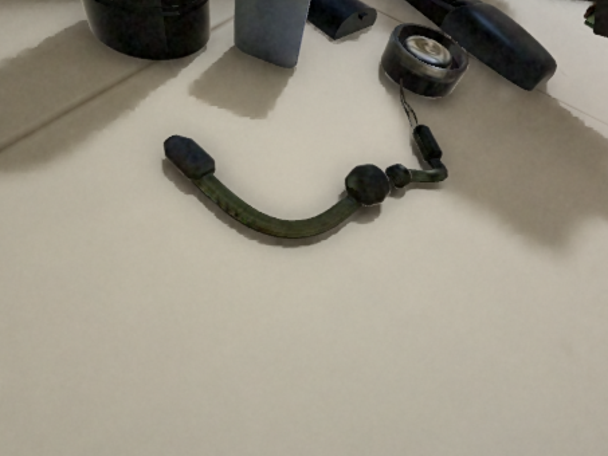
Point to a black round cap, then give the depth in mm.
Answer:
(419,63), 163 mm

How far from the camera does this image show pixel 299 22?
0.479 feet

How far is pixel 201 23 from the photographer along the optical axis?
5.92 inches

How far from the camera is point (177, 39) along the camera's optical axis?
0.480ft

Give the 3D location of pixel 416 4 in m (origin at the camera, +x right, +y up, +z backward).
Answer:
(0.093, 0.185, -0.238)

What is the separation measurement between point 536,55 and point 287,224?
22.3 centimetres

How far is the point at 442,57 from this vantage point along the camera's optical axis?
17.4cm

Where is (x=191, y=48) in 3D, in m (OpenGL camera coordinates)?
(-0.053, 0.090, -0.155)

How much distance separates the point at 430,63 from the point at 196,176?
141 millimetres

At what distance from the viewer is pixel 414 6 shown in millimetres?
241

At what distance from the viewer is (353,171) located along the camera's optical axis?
0.129 meters

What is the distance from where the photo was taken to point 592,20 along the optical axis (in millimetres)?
171

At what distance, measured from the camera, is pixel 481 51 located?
0.703 ft
